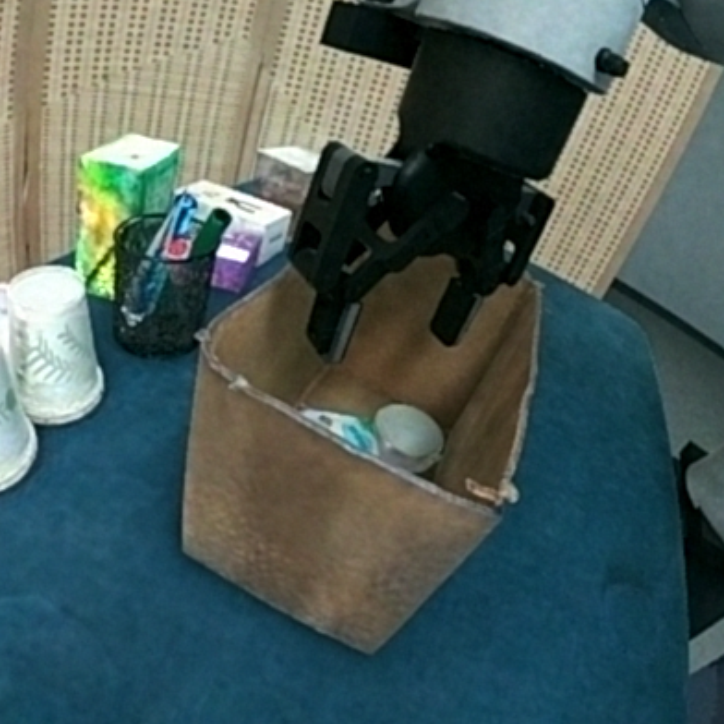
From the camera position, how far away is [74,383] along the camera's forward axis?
0.318m

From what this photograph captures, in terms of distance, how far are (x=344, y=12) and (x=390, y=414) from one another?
0.285 meters

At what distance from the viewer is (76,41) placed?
2.617ft

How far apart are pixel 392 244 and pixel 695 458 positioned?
1.661ft

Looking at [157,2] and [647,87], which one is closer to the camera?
[157,2]

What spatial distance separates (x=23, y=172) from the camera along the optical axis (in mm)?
902

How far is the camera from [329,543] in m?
0.216

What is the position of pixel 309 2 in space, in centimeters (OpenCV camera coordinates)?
(-10.4, -79.5, 95.2)

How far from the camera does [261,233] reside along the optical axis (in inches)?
21.62

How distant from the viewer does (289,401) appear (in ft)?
1.214

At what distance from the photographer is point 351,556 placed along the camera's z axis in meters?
0.215

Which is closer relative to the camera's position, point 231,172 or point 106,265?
point 106,265

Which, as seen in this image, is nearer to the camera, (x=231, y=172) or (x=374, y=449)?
(x=374, y=449)

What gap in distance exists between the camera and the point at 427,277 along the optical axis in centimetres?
38.8

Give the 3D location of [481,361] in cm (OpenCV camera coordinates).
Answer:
(9.4, -0.2, 40.1)

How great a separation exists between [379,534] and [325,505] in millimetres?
25

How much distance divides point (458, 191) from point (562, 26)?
0.088 m
